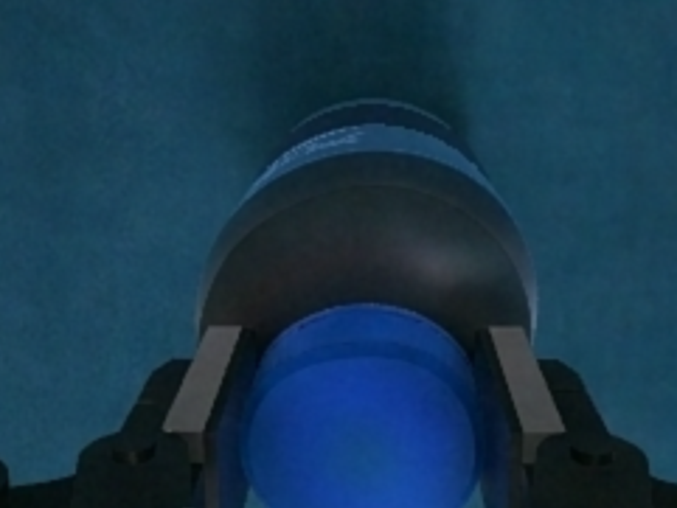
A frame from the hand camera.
How far back from the lens is the spot at pixel (186, 298)? [mm] Digits only.
305
Checking: how far is the spot at pixel (122, 91) from my camera right now? [mm] Digits only.
289
Which one is farther, camera-wise: the spot at pixel (335, 172) or the spot at pixel (49, 136)?
spot at pixel (49, 136)
Looking at this photo, is the spot at pixel (653, 265) or the spot at pixel (422, 416) farther from where the picture was taken?
spot at pixel (653, 265)
How much distance lies between the spot at pixel (422, 416) and the spot at pixel (122, 91), point to point? [mm] Digits only.
182
camera to the spot at pixel (672, 444) distance pls
[mm] Digits only.
310
How much distance lies between the spot at pixel (335, 172) and the spot at pixel (49, 136), point to point? [mm] Digits only.
149
